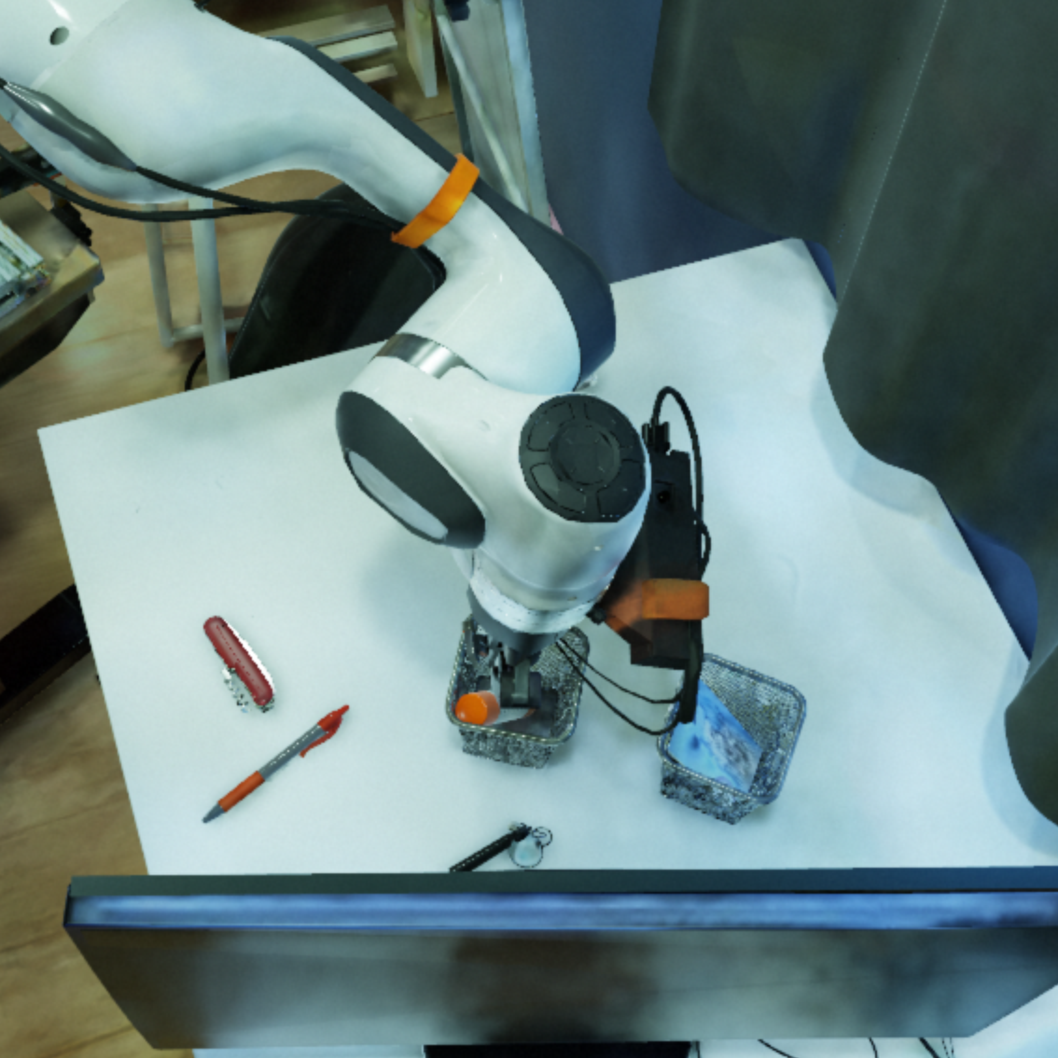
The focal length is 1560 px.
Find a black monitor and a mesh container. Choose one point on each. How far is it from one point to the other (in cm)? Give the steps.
Black monitor: at (868, 954), depth: about 85.9 cm
Mesh container: at (691, 795), depth: about 127.1 cm
Gap in the image plane: about 7.7 cm
Depth gap = 127.1 - 85.9 = 41.2 cm
Straight-line distance = sqrt(gap in the image plane^2 + depth gap^2) = sqrt(7.7^2 + 41.2^2) = 41.9 cm
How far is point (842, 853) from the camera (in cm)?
126.4
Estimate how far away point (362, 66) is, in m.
2.58
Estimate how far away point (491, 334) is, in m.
0.85
